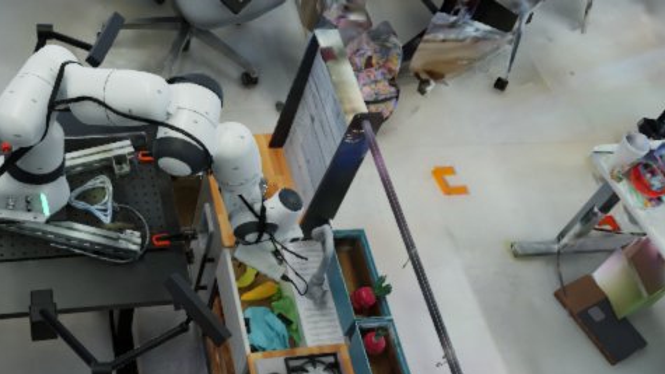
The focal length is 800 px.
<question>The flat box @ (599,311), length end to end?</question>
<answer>0.34 m</answer>
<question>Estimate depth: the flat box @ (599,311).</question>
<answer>3.03 m</answer>
